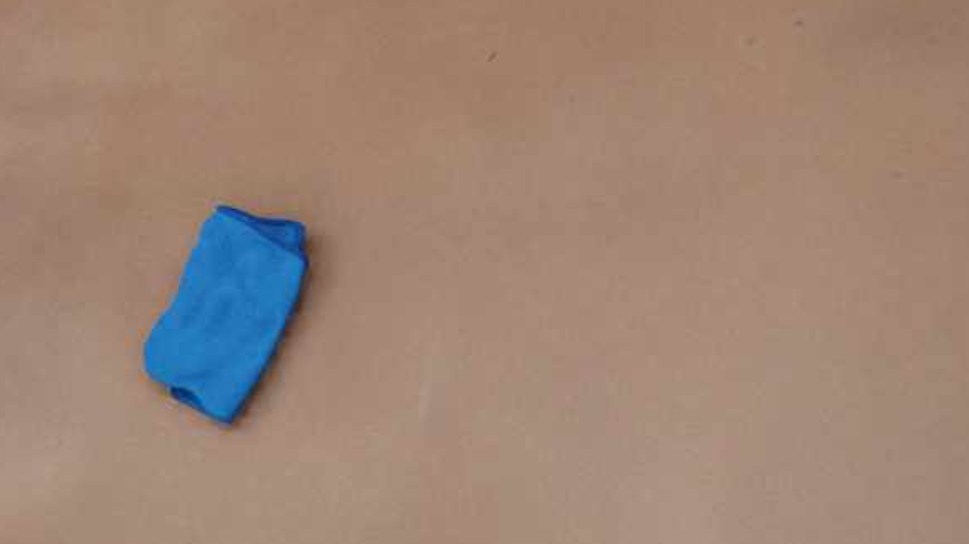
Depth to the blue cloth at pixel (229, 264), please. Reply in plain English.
The camera is 97.5 centimetres from the blue cloth at pixel (229, 264).
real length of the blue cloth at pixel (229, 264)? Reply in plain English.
Approximately 16.7 centimetres.
